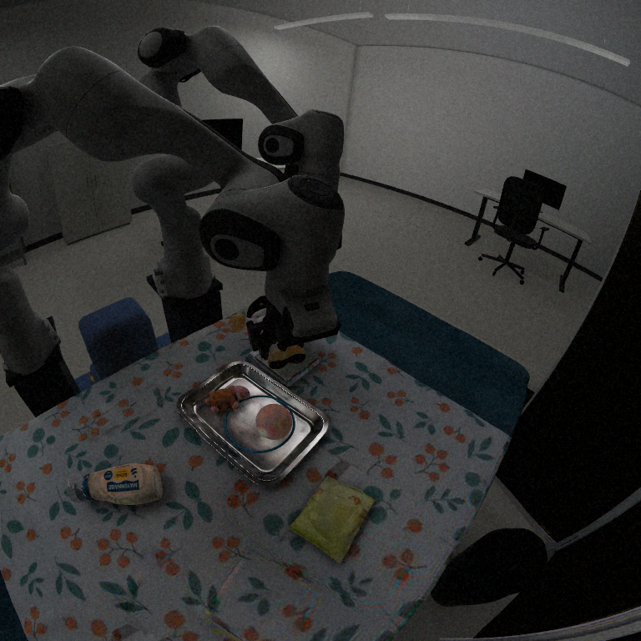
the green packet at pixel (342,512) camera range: 40.8 centimeters
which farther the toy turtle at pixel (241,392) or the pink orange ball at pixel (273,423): the toy turtle
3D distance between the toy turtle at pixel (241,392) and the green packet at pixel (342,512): 27.9 centimeters
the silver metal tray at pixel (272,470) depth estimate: 47.3 centimeters
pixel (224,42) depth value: 46.5 centimeters
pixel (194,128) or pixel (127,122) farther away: pixel (194,128)
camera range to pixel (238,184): 37.4 centimeters
